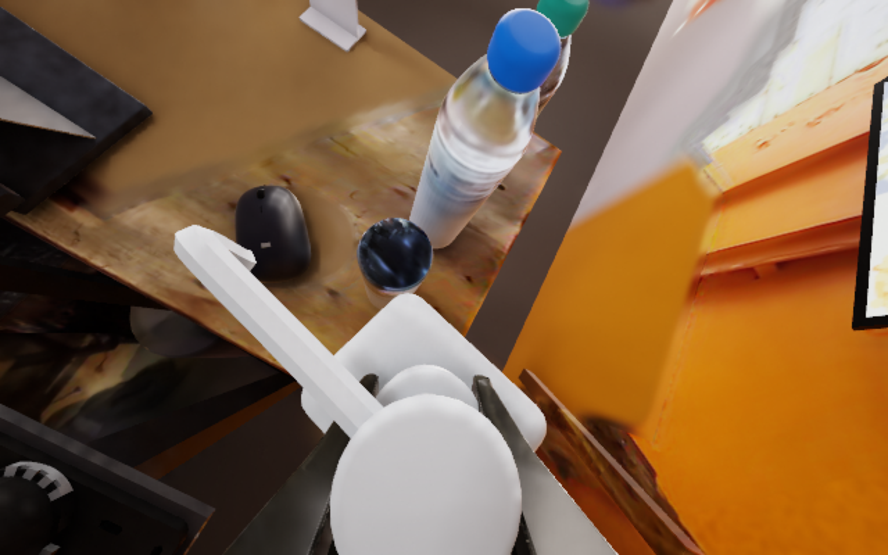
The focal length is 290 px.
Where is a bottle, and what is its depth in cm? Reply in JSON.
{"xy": [489, 120], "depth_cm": 13.8}
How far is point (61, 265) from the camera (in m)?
0.784
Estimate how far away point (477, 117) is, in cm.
13.9
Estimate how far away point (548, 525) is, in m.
0.051
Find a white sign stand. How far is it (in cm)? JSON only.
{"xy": [343, 27], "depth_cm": 34.2}
